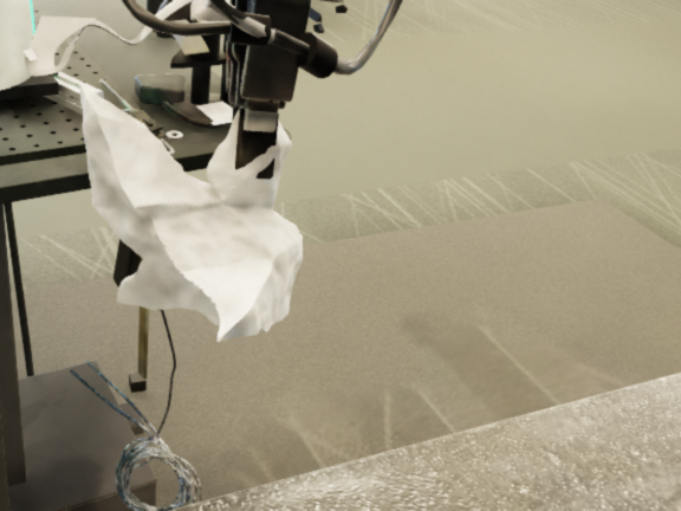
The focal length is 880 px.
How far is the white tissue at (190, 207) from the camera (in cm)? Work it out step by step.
True size ≈ 9.9 cm
Endpoints: (104, 218), (275, 198)
Size in pixels = √((275 − 104)² + (218 − 198)²) = 172 px
Depth = focal length × true size ÷ size in pixels = 880 × 9.9 ÷ 172 = 50.7 cm
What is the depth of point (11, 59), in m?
0.957
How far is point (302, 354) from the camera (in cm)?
198.9
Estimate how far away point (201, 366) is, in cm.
192.4
